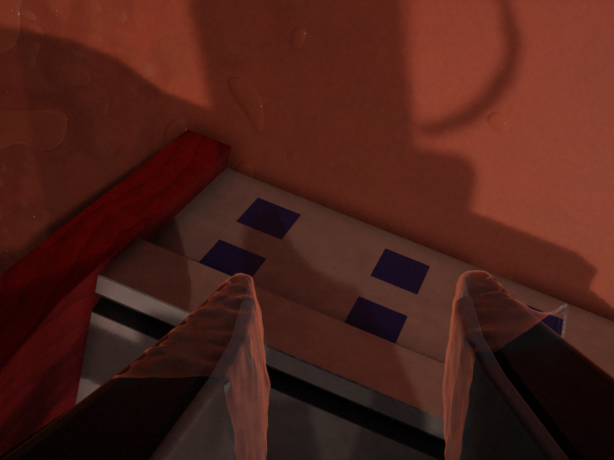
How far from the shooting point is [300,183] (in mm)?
269

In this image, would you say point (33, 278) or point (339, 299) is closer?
point (33, 278)

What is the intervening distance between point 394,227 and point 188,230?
6.0cm

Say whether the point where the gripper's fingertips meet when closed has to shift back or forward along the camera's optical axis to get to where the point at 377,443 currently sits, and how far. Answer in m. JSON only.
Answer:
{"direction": "forward", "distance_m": 0.095}

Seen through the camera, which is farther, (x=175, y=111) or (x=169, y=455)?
(x=175, y=111)

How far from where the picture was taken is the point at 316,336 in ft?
0.681

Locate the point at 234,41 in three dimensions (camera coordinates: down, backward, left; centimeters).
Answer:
(-5.1, -25.7, 2.0)

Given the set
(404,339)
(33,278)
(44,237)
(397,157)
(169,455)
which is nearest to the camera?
(169,455)

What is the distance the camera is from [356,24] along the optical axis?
0.244 metres

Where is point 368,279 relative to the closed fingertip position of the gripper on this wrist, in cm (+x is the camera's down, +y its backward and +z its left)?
(0.6, -13.3, -1.0)

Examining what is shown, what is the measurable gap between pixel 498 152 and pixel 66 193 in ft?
0.443

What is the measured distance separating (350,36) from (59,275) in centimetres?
9.9

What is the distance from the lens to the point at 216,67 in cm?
26.2

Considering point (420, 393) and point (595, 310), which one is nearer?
point (420, 393)

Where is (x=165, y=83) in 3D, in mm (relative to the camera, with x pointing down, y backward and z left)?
(-42, -269, 40)

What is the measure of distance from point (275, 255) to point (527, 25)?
85 mm

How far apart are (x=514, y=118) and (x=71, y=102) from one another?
130 mm

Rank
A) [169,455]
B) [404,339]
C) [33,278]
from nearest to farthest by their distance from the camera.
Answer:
[169,455]
[33,278]
[404,339]

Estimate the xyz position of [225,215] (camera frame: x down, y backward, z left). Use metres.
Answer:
(-0.004, -0.250, 0.021)

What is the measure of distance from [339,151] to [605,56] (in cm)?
7.5

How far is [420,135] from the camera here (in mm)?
251

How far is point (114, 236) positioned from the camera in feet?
0.709

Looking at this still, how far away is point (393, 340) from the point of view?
22.1 cm

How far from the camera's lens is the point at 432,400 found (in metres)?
0.199

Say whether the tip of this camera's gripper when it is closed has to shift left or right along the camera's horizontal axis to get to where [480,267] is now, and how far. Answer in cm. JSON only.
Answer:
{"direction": "right", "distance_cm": 4.3}

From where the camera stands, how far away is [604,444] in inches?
2.75

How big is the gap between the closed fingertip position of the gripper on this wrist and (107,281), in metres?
0.111
